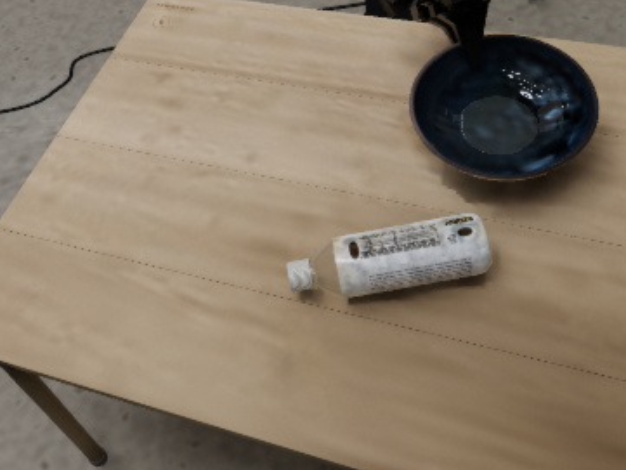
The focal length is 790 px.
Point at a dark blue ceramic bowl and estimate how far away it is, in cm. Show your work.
Position in the image: (510, 106)
Endpoints: (409, 107), (598, 107)
Apparent span = 598 - 409 = 189 px
Physical span ≈ 20.5 cm
Depth = focal length × physical span / apparent span = 790 × 20.5 / 189 = 85.7 cm
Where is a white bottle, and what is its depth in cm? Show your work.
Position in the image: (394, 247)
Endpoints: (310, 273), (490, 240)
Apparent span = √((490 - 310)² + (273 - 240)²) = 183 px
Physical span ≈ 18.6 cm
Depth = focal length × physical span / apparent span = 790 × 18.6 / 183 = 80.3 cm
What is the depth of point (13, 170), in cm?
164.9
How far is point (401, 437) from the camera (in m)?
0.748
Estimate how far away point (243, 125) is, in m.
1.018
